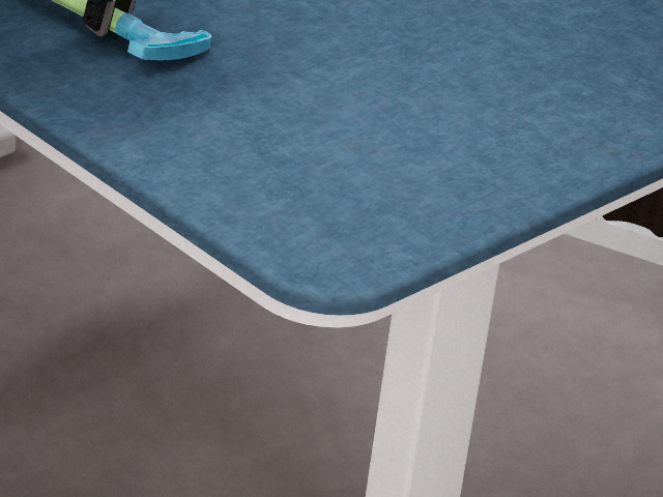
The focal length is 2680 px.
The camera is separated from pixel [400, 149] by 2.04 metres.
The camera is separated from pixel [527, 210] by 1.99 metres.
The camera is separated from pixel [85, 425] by 2.90 metres.
